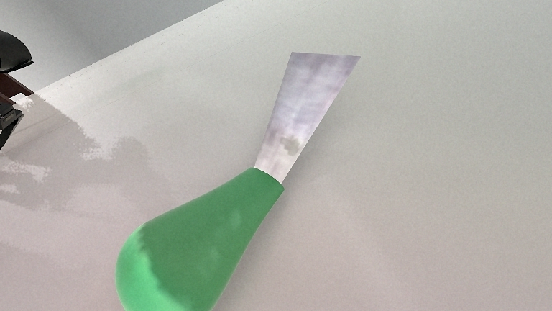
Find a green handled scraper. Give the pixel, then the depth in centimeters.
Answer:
(200, 240), 4.9 centimeters

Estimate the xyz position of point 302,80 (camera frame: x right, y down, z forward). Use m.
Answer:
(0.012, -0.034, 0.082)

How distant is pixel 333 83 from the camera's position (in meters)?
0.074

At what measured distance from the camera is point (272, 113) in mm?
86

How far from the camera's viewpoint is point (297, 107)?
0.080 m

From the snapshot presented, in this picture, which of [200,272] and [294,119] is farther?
[294,119]

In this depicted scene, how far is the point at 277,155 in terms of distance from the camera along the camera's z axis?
0.079 m

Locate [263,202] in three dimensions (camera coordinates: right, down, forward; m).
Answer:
(-0.005, 0.017, 0.066)

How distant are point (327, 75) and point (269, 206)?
60 mm

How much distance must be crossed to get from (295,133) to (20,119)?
0.561 meters

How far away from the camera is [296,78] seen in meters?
0.084

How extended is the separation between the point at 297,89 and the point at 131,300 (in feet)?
0.287

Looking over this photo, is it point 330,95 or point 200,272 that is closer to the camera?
point 200,272

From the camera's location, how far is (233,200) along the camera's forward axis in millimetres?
62

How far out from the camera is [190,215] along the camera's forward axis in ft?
0.178

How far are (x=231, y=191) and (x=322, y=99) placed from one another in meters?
0.052

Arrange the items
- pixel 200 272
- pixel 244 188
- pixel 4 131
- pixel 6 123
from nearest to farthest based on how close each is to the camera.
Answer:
1. pixel 200 272
2. pixel 244 188
3. pixel 6 123
4. pixel 4 131

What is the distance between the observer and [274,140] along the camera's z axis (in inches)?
3.21
